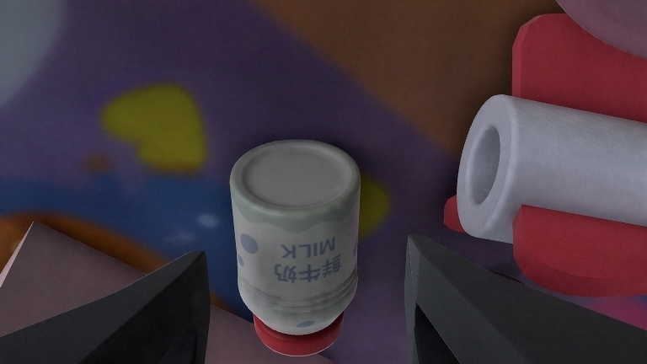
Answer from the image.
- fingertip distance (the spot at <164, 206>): 4.4 centimeters
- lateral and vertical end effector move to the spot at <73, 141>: 5.0 centimeters left; 1.6 centimeters up
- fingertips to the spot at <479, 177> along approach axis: 1.6 centimeters
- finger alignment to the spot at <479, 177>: 3.5 centimeters right; 1.2 centimeters up
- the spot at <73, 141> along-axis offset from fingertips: 2.6 centimeters
